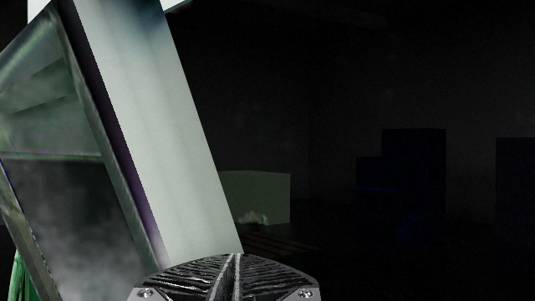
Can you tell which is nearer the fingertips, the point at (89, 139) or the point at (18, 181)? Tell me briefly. Looks like the point at (89, 139).
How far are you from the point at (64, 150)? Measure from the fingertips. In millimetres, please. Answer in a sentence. That's about 159 mm.
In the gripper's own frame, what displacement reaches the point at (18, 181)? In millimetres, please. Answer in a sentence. It's 251 mm to the left, 38 mm down and 305 mm forward.
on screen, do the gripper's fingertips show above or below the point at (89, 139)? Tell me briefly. The gripper's fingertips appear below the point at (89, 139) in the image.
